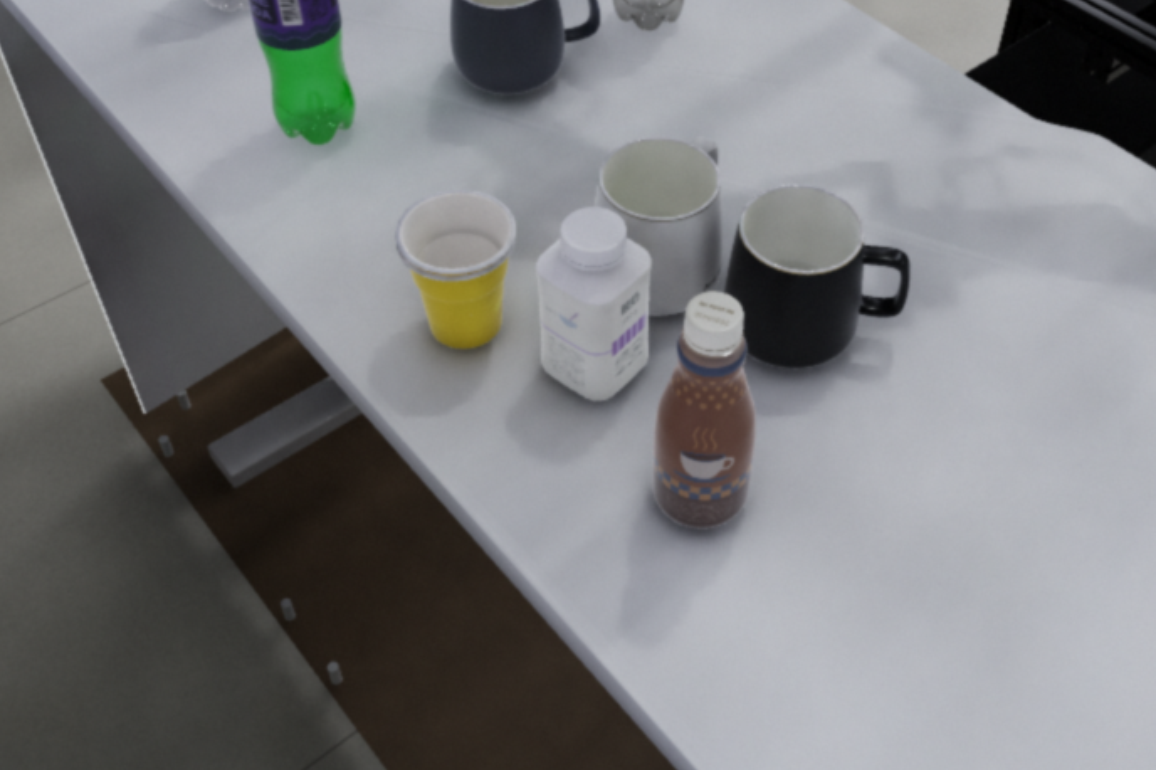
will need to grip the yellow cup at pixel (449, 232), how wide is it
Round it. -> approx. 8 cm
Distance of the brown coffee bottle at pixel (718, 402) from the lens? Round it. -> approx. 71 cm
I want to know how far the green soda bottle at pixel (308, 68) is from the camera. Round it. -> approx. 96 cm
